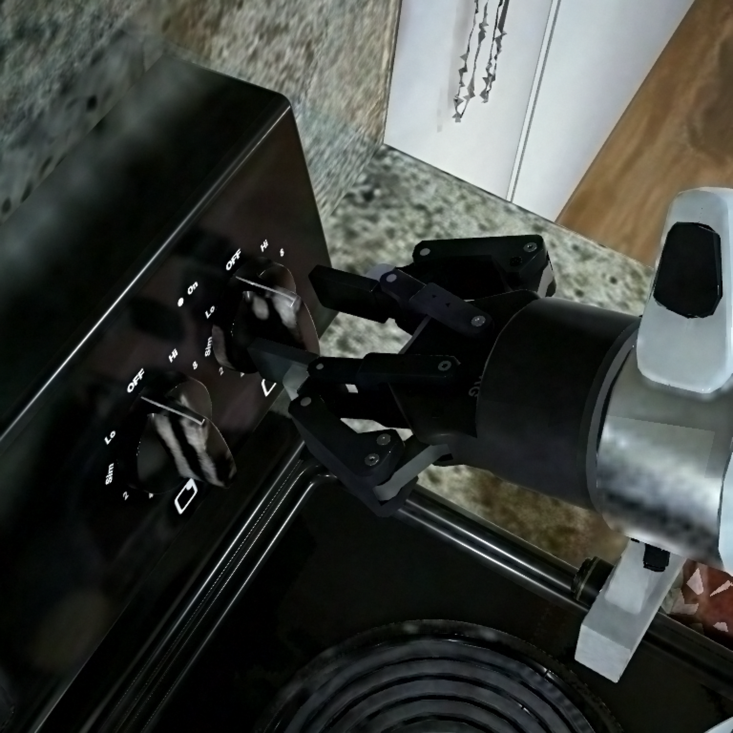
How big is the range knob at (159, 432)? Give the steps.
Actual size ≈ 4.0 cm
Edge pixels: (119, 436), (216, 428)
Size in pixels = √((216 - 119)² + (436 - 428)²) = 97 px
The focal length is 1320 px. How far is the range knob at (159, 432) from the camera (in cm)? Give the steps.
Distance from the camera = focal length · actual size / size in pixels = 1320 · 4.0 / 97 = 54.4 cm
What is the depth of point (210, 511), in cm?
72.4
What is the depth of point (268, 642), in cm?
75.1
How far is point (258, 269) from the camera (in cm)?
58.4
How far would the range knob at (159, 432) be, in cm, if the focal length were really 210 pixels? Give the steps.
Distance from the camera = focal length · actual size / size in pixels = 210 · 4.0 / 97 = 8.7 cm
